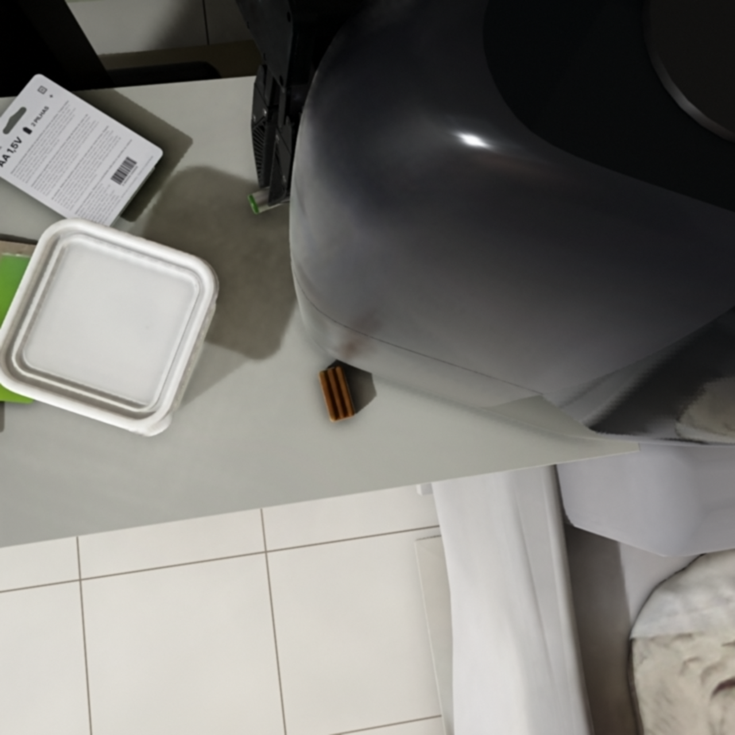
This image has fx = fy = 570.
From the lens, the small brown ribbed block near (336, 401) is about 17 inches away.
The battery packet near (66, 132) appears at a camera distance of 17 inches.
Comparing how far pixel (207, 590) and pixel (457, 521) are from the camera, the farther is pixel (207, 590).
Between pixel (138, 363) and pixel (554, 488), the one that lies farther from the camera is pixel (554, 488).
The segment joining the battery packet near (66, 132) and the small brown ribbed block near (336, 401) has a length of 11 inches.
Measured from the camera, the closer of pixel (614, 398) and pixel (460, 304) is pixel (460, 304).
Pixel (317, 104) has a depth from the camera of 7 inches.
